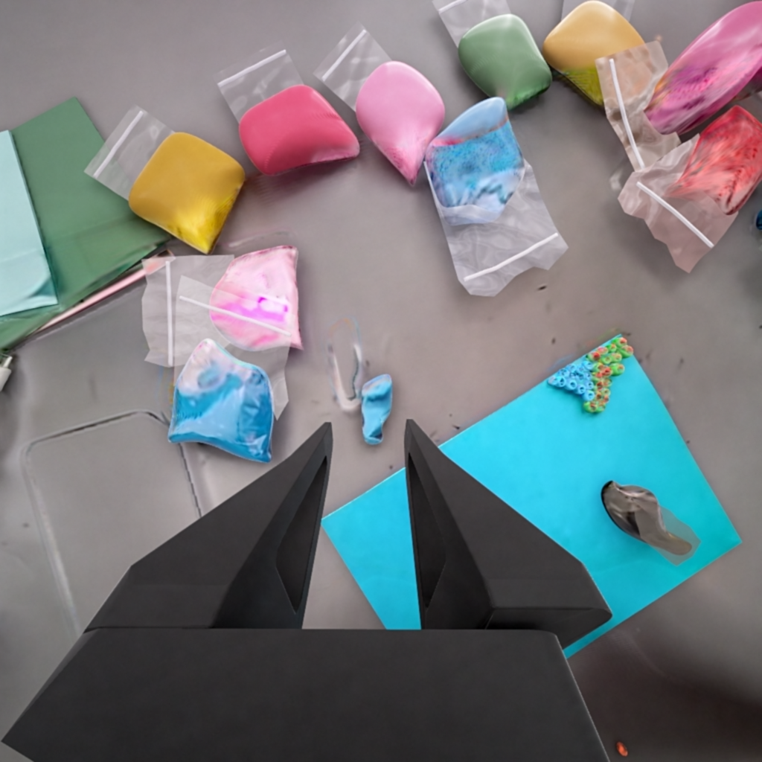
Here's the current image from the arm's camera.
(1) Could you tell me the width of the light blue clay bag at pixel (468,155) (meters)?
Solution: Approximately 0.056 meters.
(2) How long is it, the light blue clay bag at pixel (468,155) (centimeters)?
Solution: Probably 8.6 centimeters.
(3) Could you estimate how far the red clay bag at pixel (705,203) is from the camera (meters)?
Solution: Approximately 0.143 meters.
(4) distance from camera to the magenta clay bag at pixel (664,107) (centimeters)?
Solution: Close to 13.8 centimeters.
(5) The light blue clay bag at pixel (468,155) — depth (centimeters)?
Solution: The camera is 13.2 centimeters from the light blue clay bag at pixel (468,155).
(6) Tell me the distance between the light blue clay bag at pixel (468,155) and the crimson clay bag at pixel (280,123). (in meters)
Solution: Roughly 0.100 meters in a straight line.
